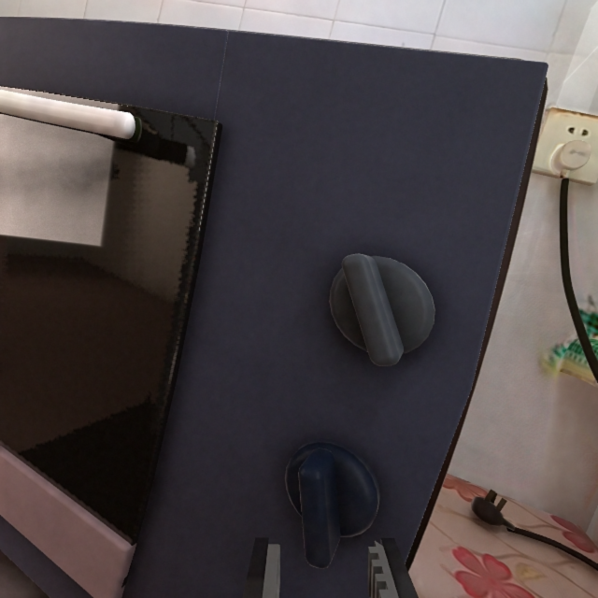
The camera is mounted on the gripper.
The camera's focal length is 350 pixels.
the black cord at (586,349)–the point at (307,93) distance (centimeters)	39.8
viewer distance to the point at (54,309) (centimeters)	17.3
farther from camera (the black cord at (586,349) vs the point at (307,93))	black cord at (586,349)
